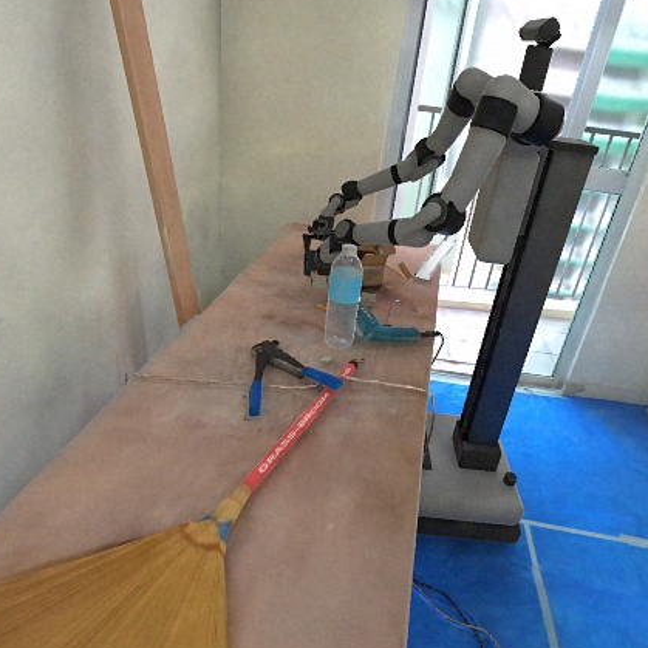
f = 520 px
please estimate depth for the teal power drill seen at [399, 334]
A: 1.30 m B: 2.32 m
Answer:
A
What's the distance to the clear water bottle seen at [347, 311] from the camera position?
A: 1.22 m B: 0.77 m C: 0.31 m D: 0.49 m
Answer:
A
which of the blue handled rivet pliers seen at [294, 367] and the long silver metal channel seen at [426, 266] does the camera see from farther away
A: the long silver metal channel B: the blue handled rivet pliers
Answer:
A
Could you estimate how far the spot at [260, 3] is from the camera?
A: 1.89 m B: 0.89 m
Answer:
A
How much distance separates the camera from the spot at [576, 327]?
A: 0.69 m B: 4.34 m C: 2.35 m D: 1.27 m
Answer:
C
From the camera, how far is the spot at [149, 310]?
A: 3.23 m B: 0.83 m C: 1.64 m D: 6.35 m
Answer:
C
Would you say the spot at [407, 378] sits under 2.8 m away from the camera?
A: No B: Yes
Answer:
B
